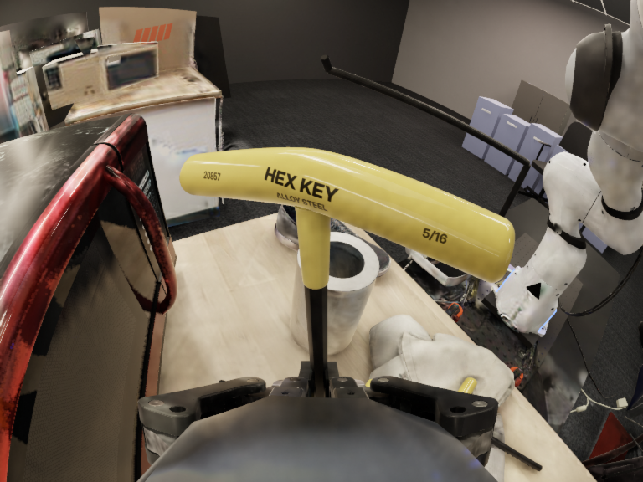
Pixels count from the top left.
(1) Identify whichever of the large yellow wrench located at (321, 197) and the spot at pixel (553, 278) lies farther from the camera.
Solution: The spot at pixel (553, 278) is deeper.
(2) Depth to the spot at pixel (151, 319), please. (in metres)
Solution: Somewhere near 0.35 metres.
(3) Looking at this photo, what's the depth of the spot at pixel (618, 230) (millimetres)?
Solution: 346 millimetres, roughly.
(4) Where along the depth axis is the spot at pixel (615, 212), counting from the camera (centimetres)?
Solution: Estimated at 33 centimetres.
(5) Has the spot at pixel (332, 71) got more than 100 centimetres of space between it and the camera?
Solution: no
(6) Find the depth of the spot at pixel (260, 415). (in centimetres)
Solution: 4 centimetres, roughly.
